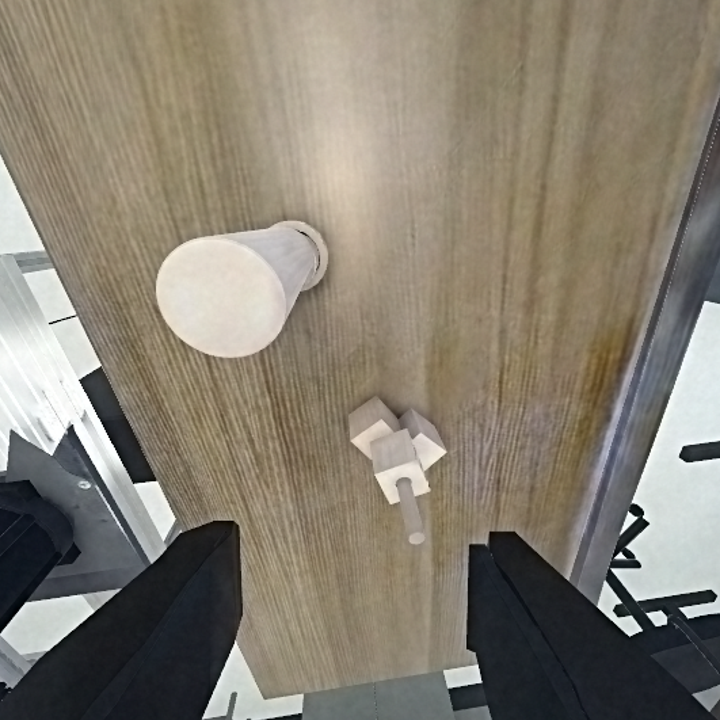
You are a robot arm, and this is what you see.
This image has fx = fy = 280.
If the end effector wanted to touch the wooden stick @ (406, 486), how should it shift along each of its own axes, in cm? 3.0 right, 4.7 down and 10.5 forward
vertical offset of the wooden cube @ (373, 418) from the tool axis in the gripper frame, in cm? 1.7 down
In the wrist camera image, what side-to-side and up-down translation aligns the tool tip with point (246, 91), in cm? 5.8 left and 17.4 up
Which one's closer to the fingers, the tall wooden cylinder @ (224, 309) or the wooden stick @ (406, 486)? tall wooden cylinder
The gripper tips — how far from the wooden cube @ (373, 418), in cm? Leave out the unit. 13.8
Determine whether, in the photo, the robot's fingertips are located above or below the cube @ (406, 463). below
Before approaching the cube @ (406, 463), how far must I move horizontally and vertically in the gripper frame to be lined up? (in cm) 3.1 right and 3.4 down
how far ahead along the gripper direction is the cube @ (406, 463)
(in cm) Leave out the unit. 10.7
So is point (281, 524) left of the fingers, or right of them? left
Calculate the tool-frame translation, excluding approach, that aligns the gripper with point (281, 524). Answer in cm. 7.2 left and 14.1 down
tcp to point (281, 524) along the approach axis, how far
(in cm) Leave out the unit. 19.4
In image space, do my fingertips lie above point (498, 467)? no
